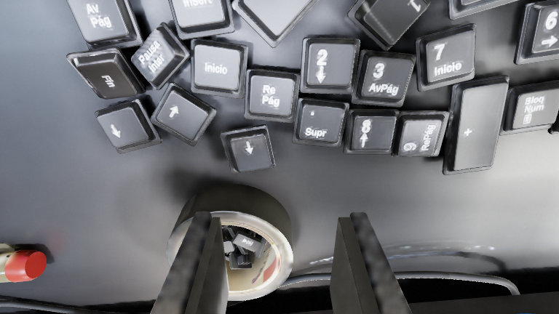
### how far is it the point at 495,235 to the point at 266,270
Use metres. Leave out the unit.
0.107

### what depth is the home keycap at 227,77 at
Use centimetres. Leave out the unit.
9.8

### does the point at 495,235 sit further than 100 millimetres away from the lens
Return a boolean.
true

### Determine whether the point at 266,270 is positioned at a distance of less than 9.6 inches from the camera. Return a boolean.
true

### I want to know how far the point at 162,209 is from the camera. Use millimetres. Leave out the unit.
136

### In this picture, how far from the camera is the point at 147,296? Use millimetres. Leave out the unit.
165

